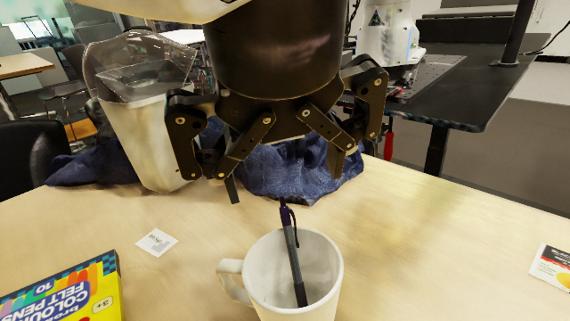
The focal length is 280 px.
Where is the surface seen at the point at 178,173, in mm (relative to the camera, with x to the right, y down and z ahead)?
(-202, 24, 526)

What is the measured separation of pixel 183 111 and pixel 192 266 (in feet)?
0.95

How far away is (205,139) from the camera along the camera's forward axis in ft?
1.81

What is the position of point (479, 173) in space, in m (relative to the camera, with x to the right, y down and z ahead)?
(1.180, 0.078, 1.687)

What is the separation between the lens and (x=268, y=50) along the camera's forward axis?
12.0 cm

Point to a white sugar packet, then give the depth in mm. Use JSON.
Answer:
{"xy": [160, 244], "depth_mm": 417}

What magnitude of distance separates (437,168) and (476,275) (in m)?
1.33

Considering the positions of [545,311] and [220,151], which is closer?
[220,151]

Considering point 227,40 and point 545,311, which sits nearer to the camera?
point 227,40

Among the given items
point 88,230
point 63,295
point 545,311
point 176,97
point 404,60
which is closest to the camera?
point 176,97

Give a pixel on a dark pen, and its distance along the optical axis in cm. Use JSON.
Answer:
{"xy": [292, 254], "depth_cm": 28.6}

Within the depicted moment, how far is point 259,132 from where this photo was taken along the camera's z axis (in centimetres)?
17.7

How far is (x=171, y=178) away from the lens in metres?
0.52

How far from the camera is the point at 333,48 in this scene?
0.440 feet

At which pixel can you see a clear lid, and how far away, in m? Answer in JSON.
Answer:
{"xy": [140, 72], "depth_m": 0.431}

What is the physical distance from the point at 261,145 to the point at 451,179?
5.106 feet

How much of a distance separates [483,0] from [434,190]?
1.17 m

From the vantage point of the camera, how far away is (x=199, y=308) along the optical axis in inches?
12.88

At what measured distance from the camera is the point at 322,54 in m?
0.13

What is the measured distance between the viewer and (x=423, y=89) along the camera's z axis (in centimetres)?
67.2
